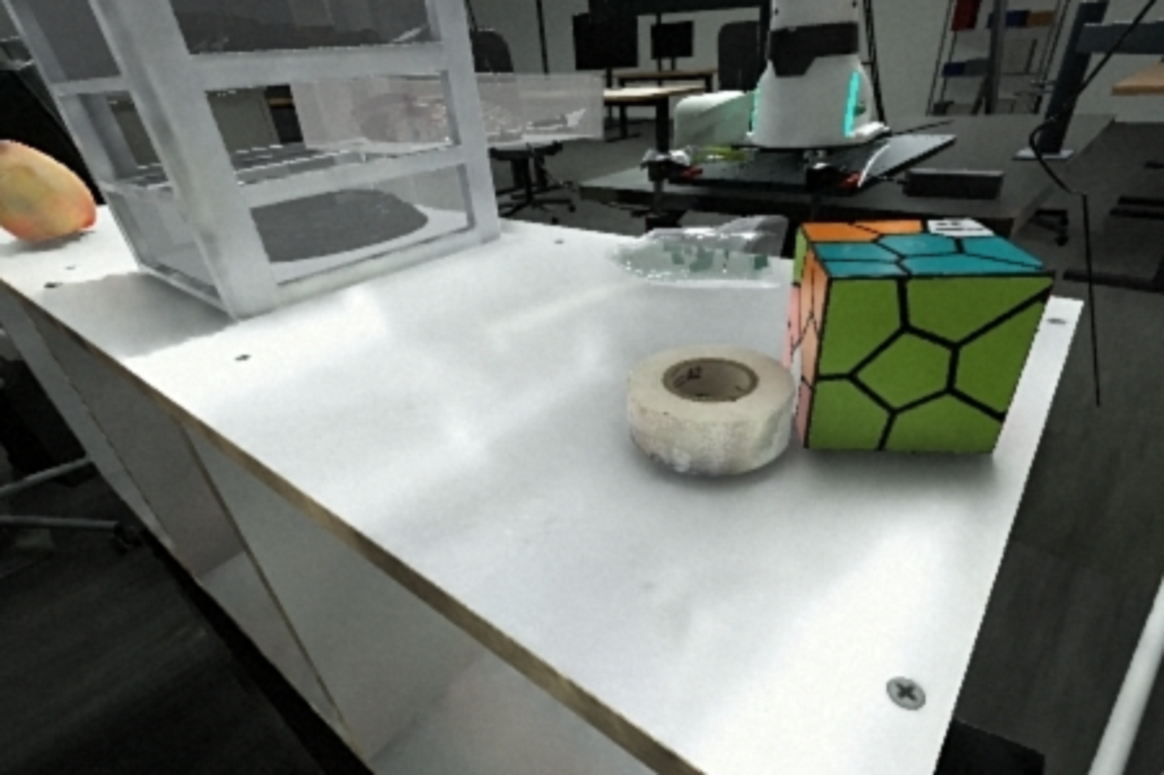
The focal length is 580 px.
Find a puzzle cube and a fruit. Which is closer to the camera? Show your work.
Puzzle cube: pixel (890, 348), depth ≈ 16.6 cm
Fruit: pixel (14, 172), depth ≈ 48.1 cm
Compare the depths: 16.6 < 48.1
Closer: puzzle cube
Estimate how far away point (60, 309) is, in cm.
35.9
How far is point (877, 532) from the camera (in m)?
0.156
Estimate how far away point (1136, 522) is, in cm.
125.8
